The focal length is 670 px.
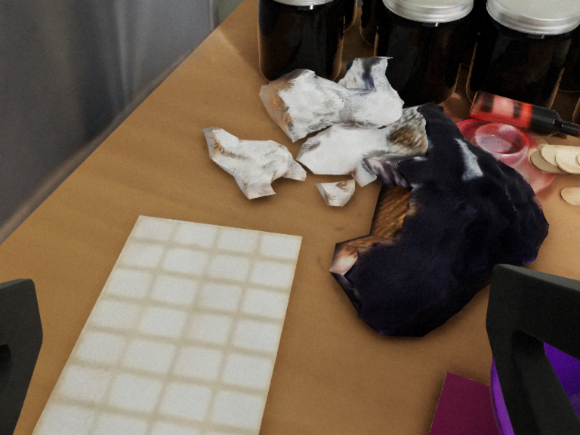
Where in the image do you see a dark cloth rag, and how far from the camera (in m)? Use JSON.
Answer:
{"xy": [470, 208], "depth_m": 0.433}

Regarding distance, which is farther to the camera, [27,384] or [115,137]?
[115,137]

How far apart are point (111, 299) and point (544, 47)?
0.372 meters

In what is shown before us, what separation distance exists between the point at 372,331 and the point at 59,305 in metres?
0.200

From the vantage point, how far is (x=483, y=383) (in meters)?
0.394

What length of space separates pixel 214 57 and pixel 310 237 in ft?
0.810

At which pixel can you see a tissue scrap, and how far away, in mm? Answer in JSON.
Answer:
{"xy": [271, 164], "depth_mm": 505}

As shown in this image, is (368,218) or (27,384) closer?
(27,384)

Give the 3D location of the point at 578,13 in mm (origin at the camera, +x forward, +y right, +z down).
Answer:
(509, 218, -154)

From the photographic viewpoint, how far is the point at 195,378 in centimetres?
39.1

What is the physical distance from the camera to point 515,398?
11.7 cm

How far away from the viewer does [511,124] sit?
545 millimetres

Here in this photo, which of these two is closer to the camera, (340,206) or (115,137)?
(340,206)

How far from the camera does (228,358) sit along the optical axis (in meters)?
0.401

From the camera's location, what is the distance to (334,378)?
1.296 ft

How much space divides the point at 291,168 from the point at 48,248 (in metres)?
0.185

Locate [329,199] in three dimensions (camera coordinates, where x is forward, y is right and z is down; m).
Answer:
(0.494, 0.029, -0.013)

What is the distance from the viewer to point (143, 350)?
0.404 meters

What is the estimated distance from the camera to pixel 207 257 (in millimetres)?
457
